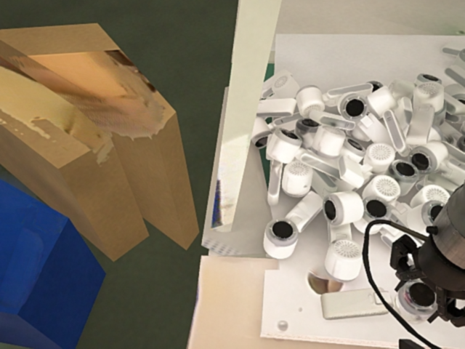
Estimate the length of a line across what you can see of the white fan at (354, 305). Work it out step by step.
True span ~ 4.1 cm
Opposite edges: (353, 290), (356, 317)
Span in pixels = sqrt((356 - 353)**2 + (317 - 290)**2) = 27 px
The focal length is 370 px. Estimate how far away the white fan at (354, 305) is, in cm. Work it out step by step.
Depth = focal length * true span / span in pixels = 370 * 4.1 / 27 = 56.2 cm
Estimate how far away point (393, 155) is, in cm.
75.8
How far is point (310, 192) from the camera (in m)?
0.749
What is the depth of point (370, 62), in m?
1.063
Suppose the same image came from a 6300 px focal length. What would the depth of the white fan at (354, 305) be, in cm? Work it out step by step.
Depth = focal length * true span / span in pixels = 6300 * 4.1 / 27 = 956.7 cm
